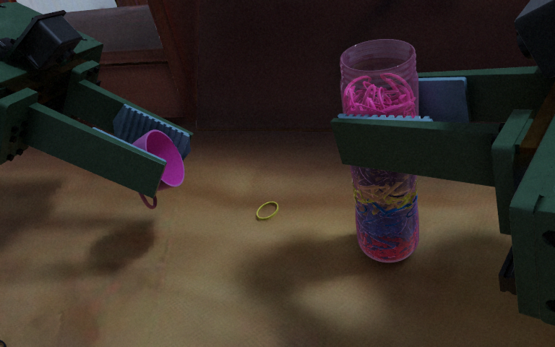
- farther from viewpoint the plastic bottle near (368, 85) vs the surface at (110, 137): the surface at (110, 137)
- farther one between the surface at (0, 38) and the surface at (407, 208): the surface at (0, 38)
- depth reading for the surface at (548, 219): 11.8 cm
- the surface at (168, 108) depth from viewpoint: 45.5 cm
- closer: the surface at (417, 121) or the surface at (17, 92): the surface at (417, 121)
